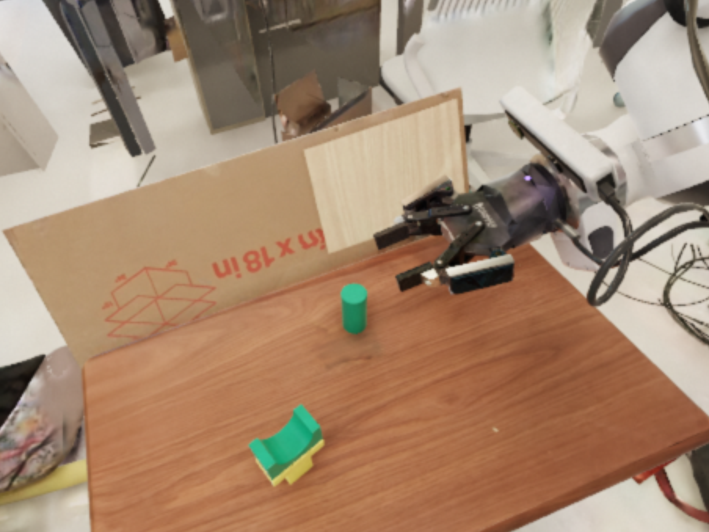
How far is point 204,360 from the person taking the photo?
0.534m

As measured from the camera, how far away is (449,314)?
0.579 meters

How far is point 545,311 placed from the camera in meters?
0.581

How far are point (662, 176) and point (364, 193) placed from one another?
0.323 m

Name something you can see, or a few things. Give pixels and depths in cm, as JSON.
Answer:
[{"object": "green cylinder", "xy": [350, 311], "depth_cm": 52.6}, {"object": "flowered rucksack", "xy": [24, 419], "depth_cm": 114.1}]

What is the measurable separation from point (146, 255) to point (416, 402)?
374mm

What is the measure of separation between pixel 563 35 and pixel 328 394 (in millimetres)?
1245

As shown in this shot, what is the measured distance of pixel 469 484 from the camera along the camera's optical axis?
17.69 inches

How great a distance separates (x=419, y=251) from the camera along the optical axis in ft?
2.125

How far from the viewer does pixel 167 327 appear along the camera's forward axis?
609mm

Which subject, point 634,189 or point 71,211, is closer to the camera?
point 634,189

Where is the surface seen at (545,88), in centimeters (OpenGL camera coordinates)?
(49.1, 46.8, -135.0)

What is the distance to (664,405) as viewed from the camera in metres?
0.505

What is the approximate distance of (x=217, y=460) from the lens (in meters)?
0.456

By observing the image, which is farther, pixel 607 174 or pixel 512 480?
pixel 512 480

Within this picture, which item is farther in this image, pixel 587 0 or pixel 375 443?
pixel 587 0

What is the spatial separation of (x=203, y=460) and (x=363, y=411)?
0.175 m

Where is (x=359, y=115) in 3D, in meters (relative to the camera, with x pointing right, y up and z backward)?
(0.005, 0.574, -1.828)
